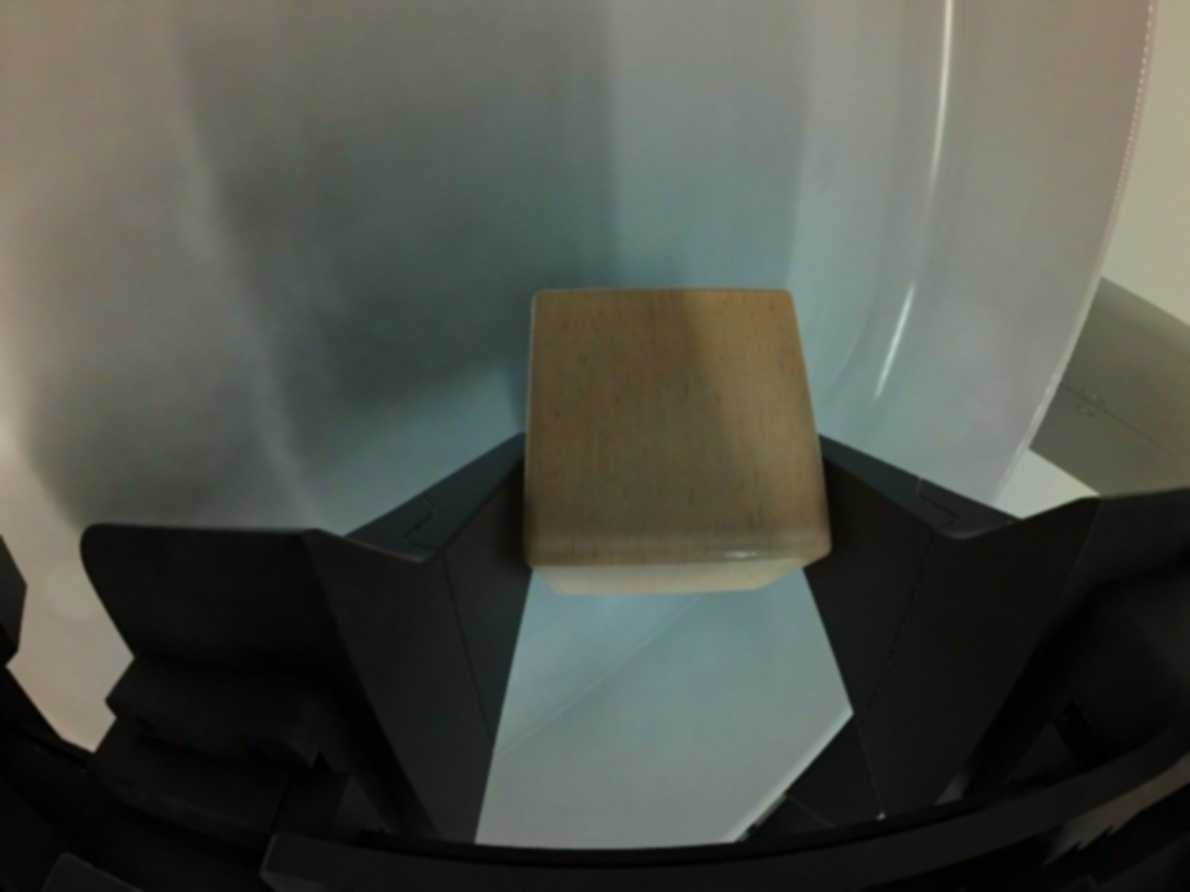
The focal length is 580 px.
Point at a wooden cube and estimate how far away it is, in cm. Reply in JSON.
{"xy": [694, 482], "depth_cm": 8.2}
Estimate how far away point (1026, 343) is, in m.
0.234
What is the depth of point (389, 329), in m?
0.109
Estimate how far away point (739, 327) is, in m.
0.091
